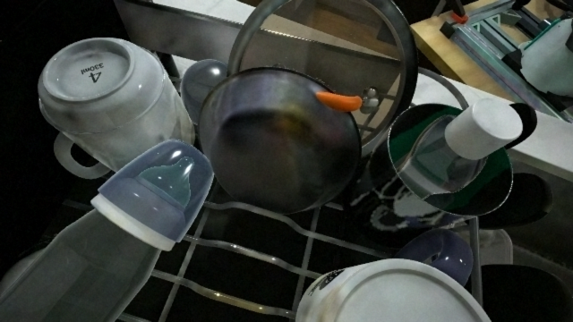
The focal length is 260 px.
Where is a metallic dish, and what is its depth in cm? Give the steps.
Position in the image: (273, 149)
Endpoints: (242, 70), (318, 207)
Size in pixels = √((318 - 242)² + (207 - 70)²) = 157 px
Physical size ≈ 11.2 cm
Depth = focal length × physical size / size in pixels = 260 × 11.2 / 157 = 18.5 cm
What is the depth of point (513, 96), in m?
0.616
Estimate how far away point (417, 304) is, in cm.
11.7
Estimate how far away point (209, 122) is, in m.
0.190
